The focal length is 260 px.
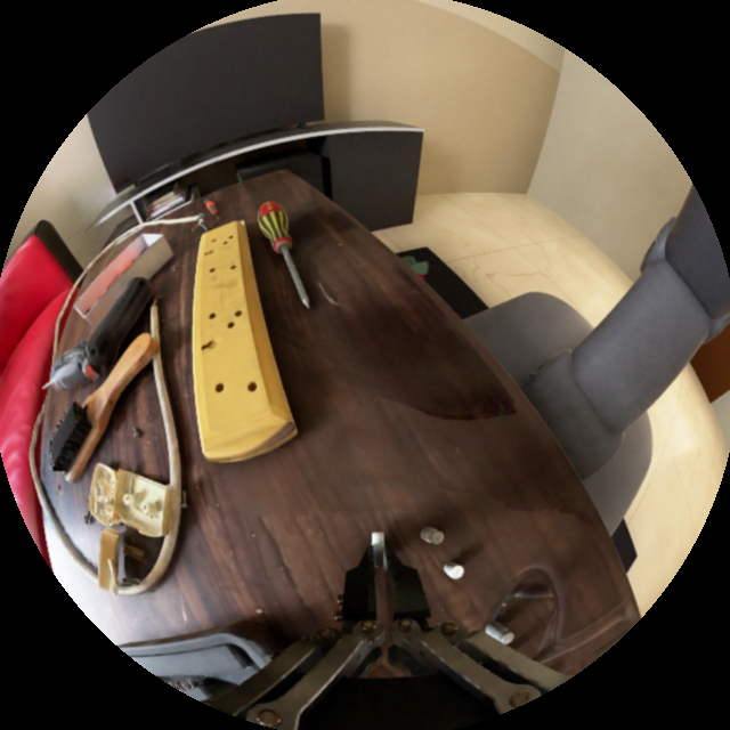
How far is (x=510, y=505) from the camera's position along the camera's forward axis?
0.132 meters

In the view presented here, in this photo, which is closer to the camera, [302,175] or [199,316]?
[199,316]

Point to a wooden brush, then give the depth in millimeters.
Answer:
(81, 436), 123 millimeters

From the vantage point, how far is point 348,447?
0.155 m

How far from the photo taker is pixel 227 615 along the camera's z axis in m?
0.091

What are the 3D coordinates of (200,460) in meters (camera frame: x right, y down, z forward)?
(-0.114, 0.066, 0.145)

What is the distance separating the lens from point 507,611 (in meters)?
0.092

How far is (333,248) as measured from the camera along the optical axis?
0.261 metres

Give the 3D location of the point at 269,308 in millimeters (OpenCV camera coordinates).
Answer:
(-84, -50, 215)

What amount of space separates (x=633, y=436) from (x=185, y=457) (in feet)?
2.402

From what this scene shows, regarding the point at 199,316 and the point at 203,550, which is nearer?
the point at 203,550

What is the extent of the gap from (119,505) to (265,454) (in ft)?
0.460

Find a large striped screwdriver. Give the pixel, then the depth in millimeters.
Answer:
(272, 217), 248 millimeters

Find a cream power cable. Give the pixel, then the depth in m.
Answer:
[176, 479], 0.130 m

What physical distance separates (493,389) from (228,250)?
27.5 cm

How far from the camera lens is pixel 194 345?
0.161 meters

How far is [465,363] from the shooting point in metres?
0.187

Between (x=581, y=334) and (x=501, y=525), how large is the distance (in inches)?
22.20

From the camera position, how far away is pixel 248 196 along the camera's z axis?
36.5cm

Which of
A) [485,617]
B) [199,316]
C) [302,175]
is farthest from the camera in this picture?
[302,175]

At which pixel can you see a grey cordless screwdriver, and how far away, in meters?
(92, 359), 0.148 meters
